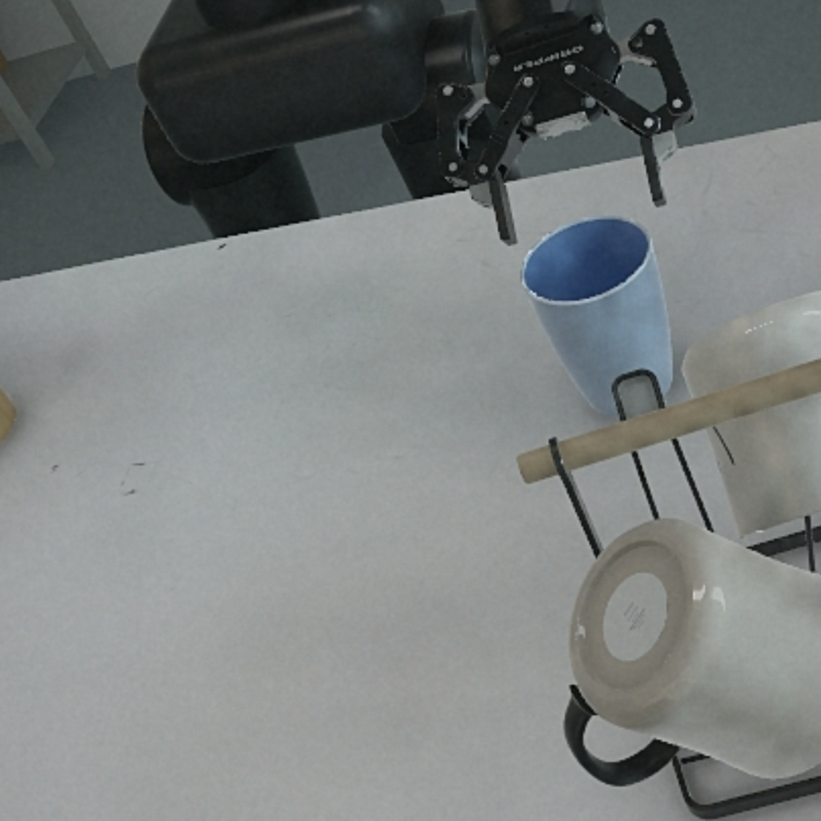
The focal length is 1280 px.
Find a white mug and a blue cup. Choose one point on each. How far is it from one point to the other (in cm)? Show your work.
White mug: pixel (777, 633), depth ≈ 50.0 cm
Blue cup: pixel (572, 267), depth ≈ 78.7 cm
Difference in the image plane ≈ 18.2 cm
Depth difference = 78.7 - 50.0 = 28.7 cm
Straight-line distance = √(difference in the image plane² + depth difference²) = √(18.2² + 28.7²) = 34.0 cm
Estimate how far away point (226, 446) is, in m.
0.920
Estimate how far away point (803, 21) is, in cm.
234.9
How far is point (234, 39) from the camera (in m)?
1.145
